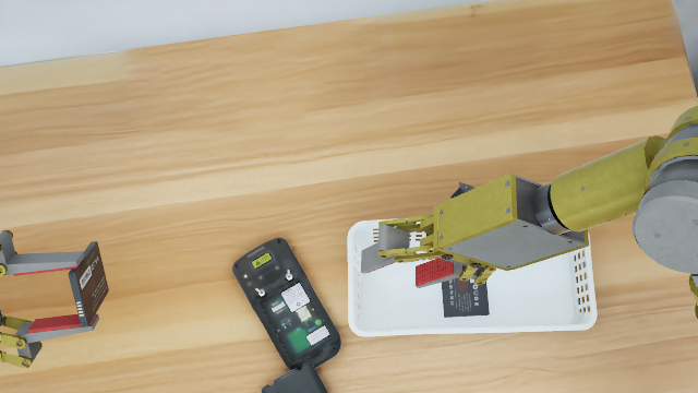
Question: Any idea how far the black battery near (91,277) is from the spot at pixel (402,52)? In centimeters, please.
Answer: Measured in 3D, the distance from the black battery near (91,277) to the spot at pixel (402,52) is 49.6 centimeters.

Question: How far back from the lens is the black battery near (91,277)? In centimeters, please.
Answer: From the viewpoint of this photo, the black battery near (91,277) is 74.2 centimeters away.

Question: Report the depth value at the spot at pixel (442,105). In centimeters, please.
Answer: The spot at pixel (442,105) sits 102.2 centimeters from the camera.

